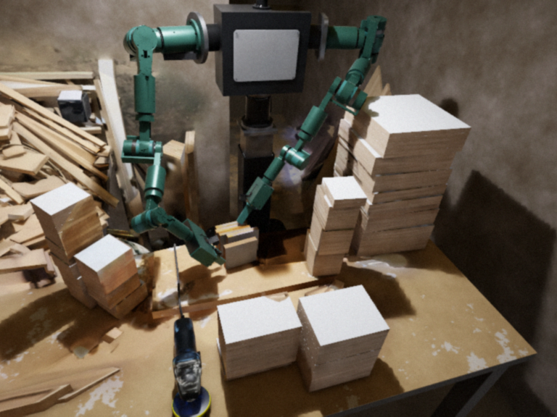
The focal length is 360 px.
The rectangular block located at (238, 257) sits 129.0 cm from the camera.
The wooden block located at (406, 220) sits 139.9 cm from the camera.
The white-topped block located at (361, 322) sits 93.1 cm from the camera.
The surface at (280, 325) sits 93.7 cm from the camera.
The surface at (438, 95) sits 196.5 cm from the camera.
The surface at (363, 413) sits 170.1 cm from the camera.
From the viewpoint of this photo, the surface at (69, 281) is 112.5 cm away.
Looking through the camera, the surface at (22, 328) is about 108.6 cm away.
